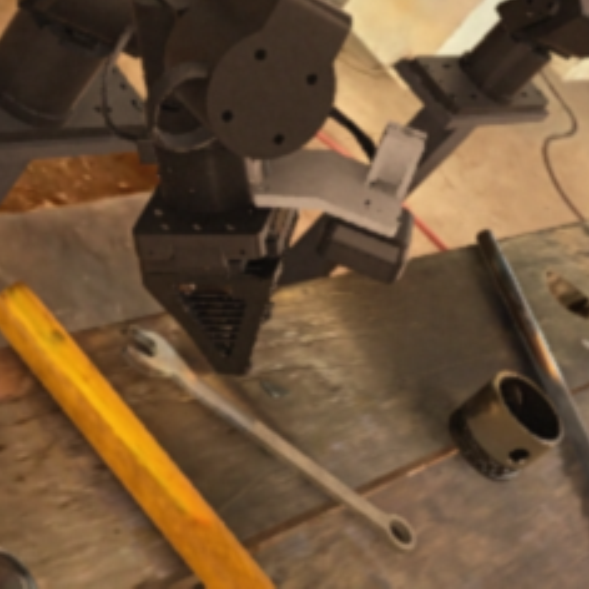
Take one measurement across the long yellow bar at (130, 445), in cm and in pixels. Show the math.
Real span ≈ 2.6 cm
Endpoints: (107, 465), (148, 431)
Apparent span = √((148 − 107)² + (465 − 431)²) = 53 px
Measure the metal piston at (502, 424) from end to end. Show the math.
Real span ≈ 5.2 cm
Endpoints: (478, 392), (531, 461)
Apparent span = √((531 − 478)² + (461 − 392)²) = 87 px
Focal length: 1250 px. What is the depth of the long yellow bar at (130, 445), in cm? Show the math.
Distance from the camera = focal length × real span / apparent span = 1250 × 2.6 / 53 = 61.3 cm
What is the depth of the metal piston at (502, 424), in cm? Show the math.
Distance from the camera = focal length × real span / apparent span = 1250 × 5.2 / 87 = 74.7 cm
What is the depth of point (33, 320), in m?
0.626
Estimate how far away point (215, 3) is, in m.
0.538
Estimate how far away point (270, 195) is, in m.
0.592
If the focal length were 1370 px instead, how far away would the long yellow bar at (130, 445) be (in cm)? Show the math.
Distance from the camera = focal length × real span / apparent span = 1370 × 2.6 / 53 = 67.2 cm
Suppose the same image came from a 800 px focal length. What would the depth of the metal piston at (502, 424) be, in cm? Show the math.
Distance from the camera = focal length × real span / apparent span = 800 × 5.2 / 87 = 47.8 cm
